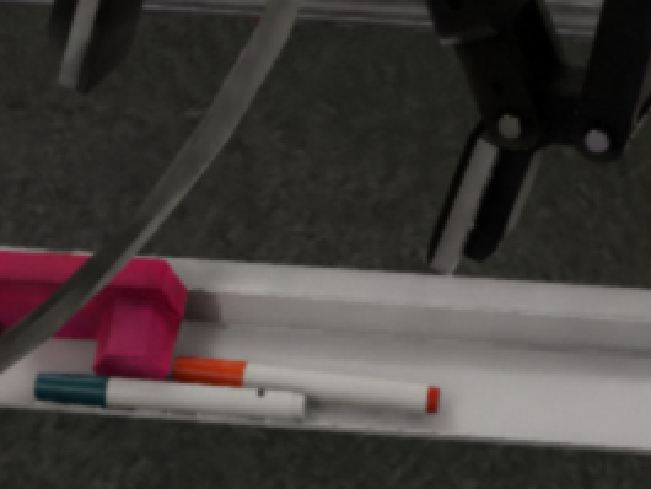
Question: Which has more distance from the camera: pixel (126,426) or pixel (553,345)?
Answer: Pixel (126,426)

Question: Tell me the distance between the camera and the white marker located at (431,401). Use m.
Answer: 1.08 metres

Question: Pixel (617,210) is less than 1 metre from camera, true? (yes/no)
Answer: No

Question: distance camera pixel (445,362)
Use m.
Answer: 1.12 metres

